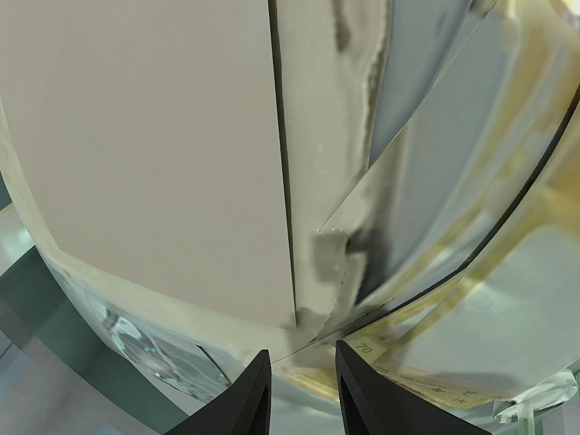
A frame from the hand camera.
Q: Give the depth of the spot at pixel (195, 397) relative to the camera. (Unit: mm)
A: 654 millimeters
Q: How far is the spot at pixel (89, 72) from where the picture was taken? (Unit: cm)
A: 13.6 centimeters
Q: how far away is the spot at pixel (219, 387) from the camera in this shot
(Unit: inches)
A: 18.6 inches
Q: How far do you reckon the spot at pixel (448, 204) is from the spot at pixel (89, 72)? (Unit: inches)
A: 10.0 inches
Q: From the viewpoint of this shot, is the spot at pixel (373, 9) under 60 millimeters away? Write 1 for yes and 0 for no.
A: 0
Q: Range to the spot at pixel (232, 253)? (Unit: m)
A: 0.186 meters
